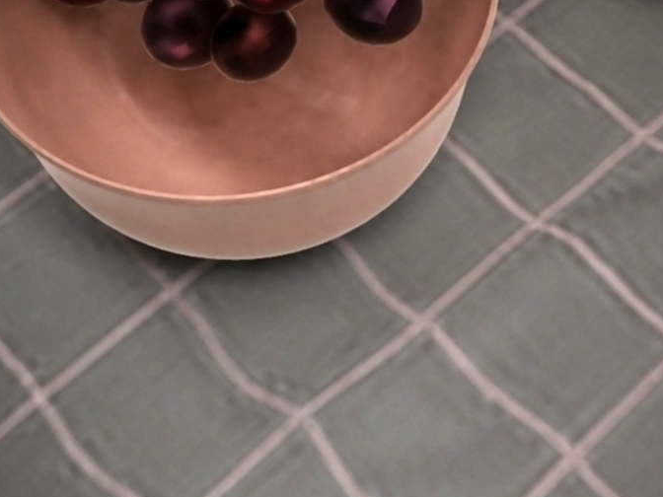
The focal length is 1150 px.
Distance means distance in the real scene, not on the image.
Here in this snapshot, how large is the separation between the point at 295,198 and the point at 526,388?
0.247 ft

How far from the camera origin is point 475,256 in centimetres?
27.4

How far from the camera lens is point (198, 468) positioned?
0.25 m

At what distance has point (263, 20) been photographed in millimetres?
236

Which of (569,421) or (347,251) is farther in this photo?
(347,251)

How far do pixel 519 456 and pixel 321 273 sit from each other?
6.3 cm

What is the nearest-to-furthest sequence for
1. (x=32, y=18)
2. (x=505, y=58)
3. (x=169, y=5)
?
(x=169, y=5)
(x=32, y=18)
(x=505, y=58)

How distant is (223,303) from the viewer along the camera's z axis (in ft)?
0.89

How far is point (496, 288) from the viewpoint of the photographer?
0.881 feet

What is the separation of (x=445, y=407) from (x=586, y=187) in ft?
0.22

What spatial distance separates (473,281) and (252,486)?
7.0cm

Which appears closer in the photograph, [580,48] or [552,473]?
[552,473]

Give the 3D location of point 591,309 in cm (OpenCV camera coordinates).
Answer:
(6.1, 1.4, 26.8)

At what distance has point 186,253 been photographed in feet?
0.83

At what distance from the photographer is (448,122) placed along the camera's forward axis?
25.2 cm

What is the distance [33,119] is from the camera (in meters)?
0.26

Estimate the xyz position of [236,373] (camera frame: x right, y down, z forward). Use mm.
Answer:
(-22, 29, 264)

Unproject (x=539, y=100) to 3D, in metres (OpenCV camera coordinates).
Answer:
(0.054, -0.038, 0.296)

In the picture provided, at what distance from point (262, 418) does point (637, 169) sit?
111 mm

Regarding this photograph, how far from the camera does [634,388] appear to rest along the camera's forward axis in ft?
0.85

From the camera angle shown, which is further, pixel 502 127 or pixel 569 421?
pixel 502 127

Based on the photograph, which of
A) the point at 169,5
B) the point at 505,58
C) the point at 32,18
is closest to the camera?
the point at 169,5

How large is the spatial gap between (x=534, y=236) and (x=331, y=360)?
5.8 cm
